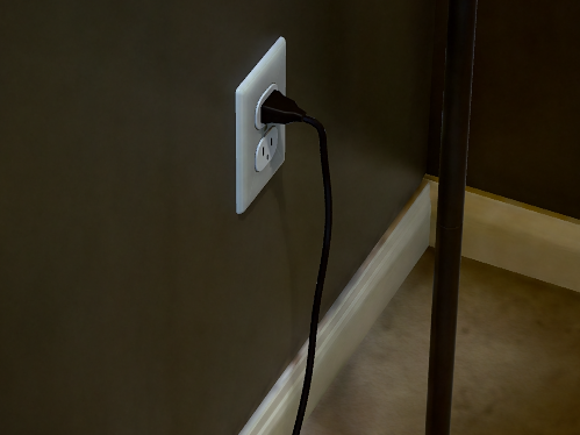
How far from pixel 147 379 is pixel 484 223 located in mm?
505

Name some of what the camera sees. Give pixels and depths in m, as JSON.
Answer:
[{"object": "power cord", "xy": [323, 136], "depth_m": 1.844}, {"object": "floor lamp", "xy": [465, 45], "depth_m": 1.509}, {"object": "wall socket", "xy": [252, 169], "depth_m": 1.873}]

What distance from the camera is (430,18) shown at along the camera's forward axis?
2146 mm

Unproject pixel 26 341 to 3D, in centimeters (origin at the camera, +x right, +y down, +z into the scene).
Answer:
(-15.9, 7.5, 162.6)

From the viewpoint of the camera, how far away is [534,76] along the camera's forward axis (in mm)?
2144

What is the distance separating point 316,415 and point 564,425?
19.6 centimetres

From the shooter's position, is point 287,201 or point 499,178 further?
point 499,178

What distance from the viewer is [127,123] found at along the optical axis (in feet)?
5.464

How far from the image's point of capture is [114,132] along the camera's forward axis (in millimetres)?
1651

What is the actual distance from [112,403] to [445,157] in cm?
34.0

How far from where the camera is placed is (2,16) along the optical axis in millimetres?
1467

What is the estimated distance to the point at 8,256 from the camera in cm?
156.7

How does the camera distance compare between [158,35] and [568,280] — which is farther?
[568,280]

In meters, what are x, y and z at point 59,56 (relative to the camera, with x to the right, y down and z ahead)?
(-0.132, -0.092, 1.548)

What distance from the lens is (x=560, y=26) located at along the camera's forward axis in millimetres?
2102

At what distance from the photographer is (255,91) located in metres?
1.832

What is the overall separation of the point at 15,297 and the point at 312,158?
44.7 centimetres

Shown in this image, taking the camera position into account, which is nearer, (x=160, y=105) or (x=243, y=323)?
(x=160, y=105)
